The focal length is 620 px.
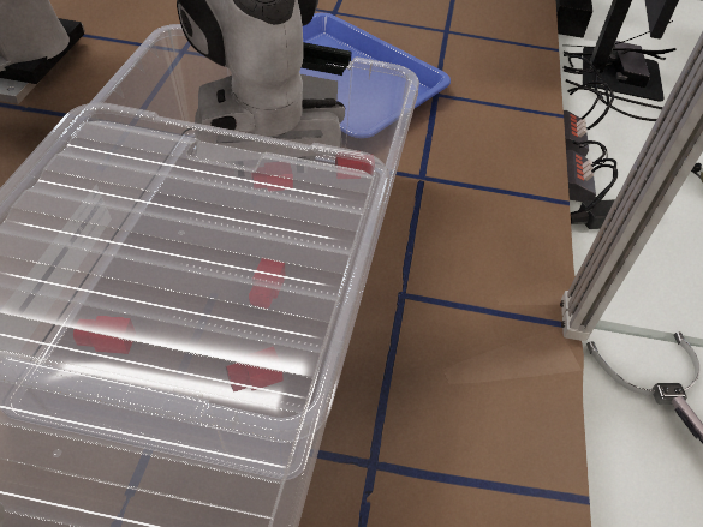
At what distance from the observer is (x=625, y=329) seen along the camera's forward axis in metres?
0.92

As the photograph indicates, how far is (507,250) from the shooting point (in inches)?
35.08

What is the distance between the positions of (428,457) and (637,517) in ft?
0.92

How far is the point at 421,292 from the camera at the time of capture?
2.720 ft

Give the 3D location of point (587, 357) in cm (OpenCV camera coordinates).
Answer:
(34.2, 13.6, 86.7)

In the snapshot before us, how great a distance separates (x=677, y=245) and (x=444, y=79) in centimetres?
50.3

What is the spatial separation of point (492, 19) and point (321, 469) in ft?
3.56

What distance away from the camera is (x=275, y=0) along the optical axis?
68.2cm

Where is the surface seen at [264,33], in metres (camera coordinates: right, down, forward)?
(-0.091, -0.248, 0.682)

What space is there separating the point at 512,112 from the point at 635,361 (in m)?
0.51

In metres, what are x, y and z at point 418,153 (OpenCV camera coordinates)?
(0.115, -0.183, 1.030)

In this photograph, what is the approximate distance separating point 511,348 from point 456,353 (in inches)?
2.89

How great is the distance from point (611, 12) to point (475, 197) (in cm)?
64.4

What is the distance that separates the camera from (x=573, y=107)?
129.2cm

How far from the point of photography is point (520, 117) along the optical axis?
3.667 ft

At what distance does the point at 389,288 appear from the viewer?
0.83 meters

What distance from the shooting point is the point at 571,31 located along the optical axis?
1.49 m

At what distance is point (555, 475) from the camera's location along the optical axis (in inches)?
26.09
